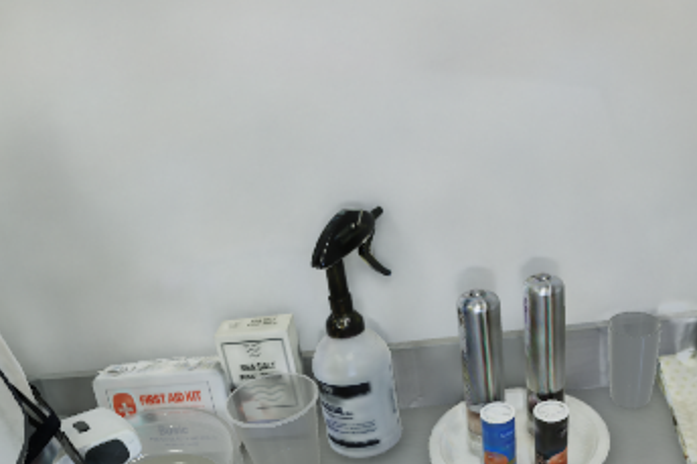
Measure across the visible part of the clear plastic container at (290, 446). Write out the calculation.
Real span ≈ 9.6 cm
Opposite edges: (239, 431), (317, 429)
Span in pixels = √((317 - 239)² + (431 - 429)²) = 78 px
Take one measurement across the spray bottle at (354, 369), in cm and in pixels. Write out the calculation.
Real span ≈ 31.5 cm
Opposite edges: (343, 209), (360, 457)
Span in pixels = √((360 - 343)² + (457 - 209)²) = 249 px
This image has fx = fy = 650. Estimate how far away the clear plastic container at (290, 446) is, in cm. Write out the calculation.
Depth = focal length · real span / span in pixels = 650 · 9.6 / 78 = 80.0 cm
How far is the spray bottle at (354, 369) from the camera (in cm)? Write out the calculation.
Depth = focal length · real span / span in pixels = 650 · 31.5 / 249 = 82.2 cm
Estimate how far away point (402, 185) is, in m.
0.800
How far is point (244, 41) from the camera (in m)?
0.721
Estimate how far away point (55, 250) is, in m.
0.839
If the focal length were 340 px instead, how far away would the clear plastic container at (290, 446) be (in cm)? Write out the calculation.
Depth = focal length · real span / span in pixels = 340 · 9.6 / 78 = 41.8 cm
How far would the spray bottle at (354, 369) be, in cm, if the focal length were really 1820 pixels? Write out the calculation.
Depth = focal length · real span / span in pixels = 1820 · 31.5 / 249 = 230.2 cm
